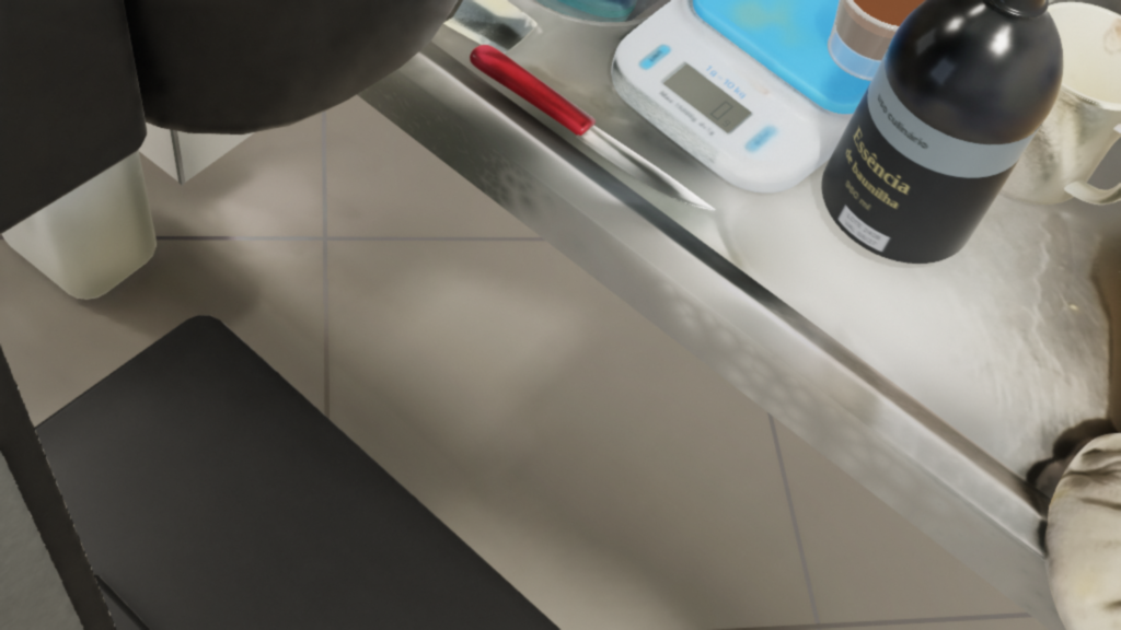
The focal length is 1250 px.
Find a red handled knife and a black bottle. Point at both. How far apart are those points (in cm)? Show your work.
Red handled knife: pixel (587, 130), depth ≈ 76.7 cm
Black bottle: pixel (921, 199), depth ≈ 69.2 cm
Gap across the image ≈ 18.9 cm
Depth gap = 76.7 - 69.2 = 7.5 cm
Distance = √(gap across the image² + depth gap²) = √(18.9² + 7.5²) = 20.3 cm
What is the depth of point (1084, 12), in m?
0.759
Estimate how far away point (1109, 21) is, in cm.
75.9
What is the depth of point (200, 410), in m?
1.205
